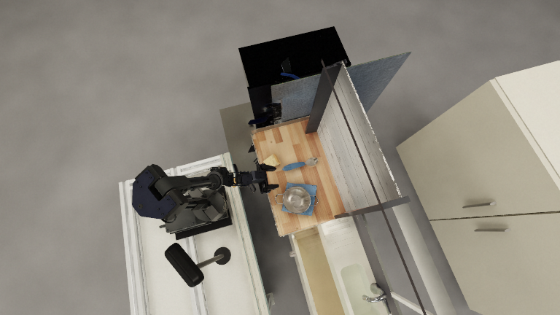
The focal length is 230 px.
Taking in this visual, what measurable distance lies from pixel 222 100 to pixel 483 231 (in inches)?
57.92

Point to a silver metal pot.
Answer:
[295,197]

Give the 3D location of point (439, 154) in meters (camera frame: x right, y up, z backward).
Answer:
(0.720, 0.015, -1.062)

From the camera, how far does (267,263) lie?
123.9cm

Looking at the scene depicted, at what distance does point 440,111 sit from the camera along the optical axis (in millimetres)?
1500

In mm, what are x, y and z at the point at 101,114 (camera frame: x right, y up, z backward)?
(-1138, 277, -1499)

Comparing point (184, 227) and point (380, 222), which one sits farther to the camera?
point (380, 222)

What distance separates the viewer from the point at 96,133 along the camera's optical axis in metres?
1.460

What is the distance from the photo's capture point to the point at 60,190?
53.33 inches

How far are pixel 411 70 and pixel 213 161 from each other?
57.97 inches

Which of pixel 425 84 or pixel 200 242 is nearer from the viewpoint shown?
pixel 200 242

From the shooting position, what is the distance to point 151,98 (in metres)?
1.531

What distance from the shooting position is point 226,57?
1.627 m

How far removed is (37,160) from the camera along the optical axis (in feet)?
4.619

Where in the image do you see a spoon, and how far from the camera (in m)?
(313,160), 0.868 m

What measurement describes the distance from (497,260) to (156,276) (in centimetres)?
127.5

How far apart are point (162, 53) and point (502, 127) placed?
1.882 meters

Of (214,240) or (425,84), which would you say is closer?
(214,240)

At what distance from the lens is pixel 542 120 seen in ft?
2.350
